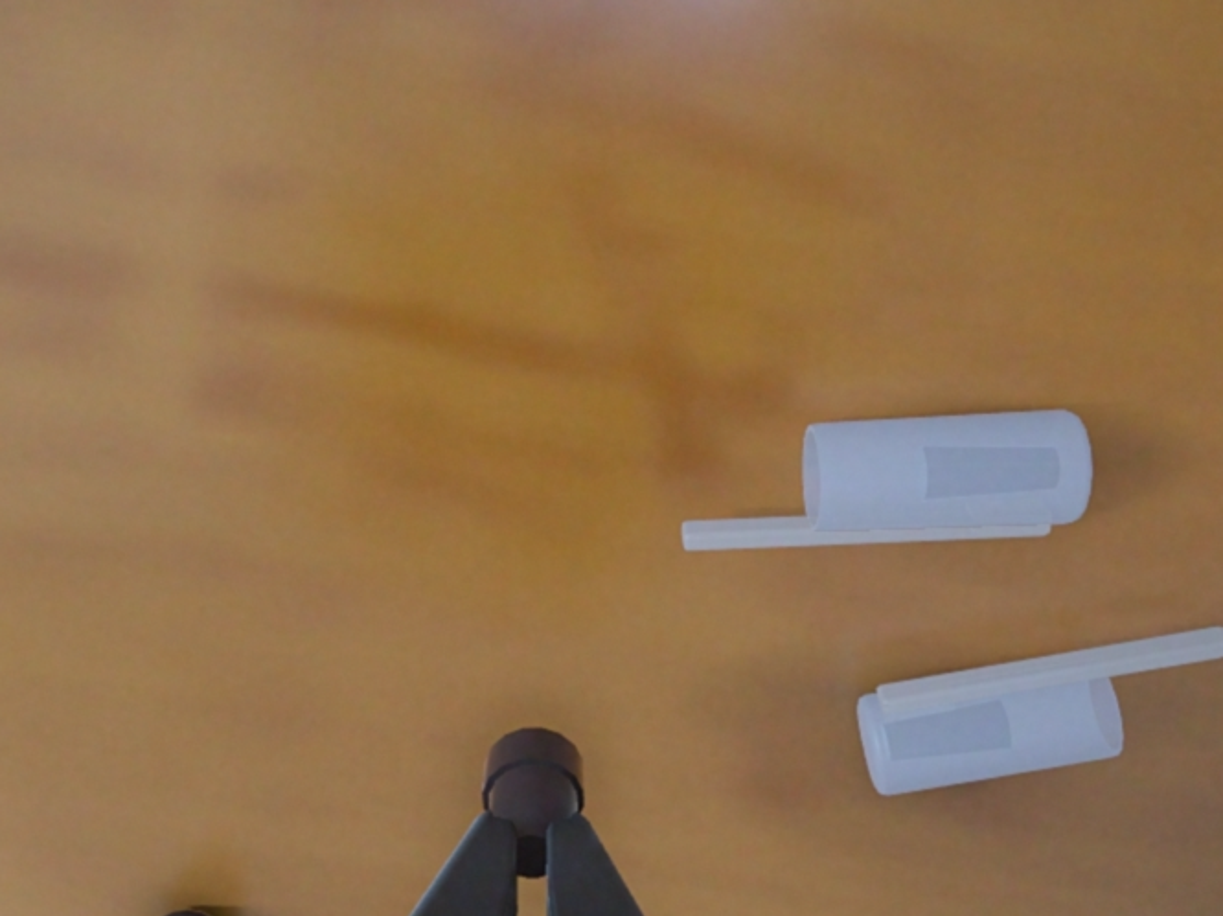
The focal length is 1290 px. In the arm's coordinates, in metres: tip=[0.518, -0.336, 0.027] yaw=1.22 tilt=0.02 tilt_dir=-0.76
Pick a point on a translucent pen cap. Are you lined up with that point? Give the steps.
Translucent pen cap: at (982, 453)
Where the gripper would land: (538, 693)
Offset right in the image ~ 0.040 m
Offset up in the image ~ 0.034 m
Image right, in the arm's axes = (cos(yaw), sin(yaw)) = (cos(1.22), sin(1.22)) = (0.344, 0.939)
Image up, in the arm's axes = (-sin(yaw), cos(yaw)) = (-0.939, 0.344)
Move = offset right * image right + offset up * image up = 0.040 * (0.344, 0.939) + 0.034 * (-0.939, 0.344) = (-0.018, 0.049) m
Goal = tip + move = (0.518, -0.336) + (-0.018, 0.049) = (0.500, -0.287) m
Distance to move = sqrt((-0.018)**2 + 0.049**2) = 0.052 m
Lined up (within 0.02 m)? 0.052 >= 0.02, so no
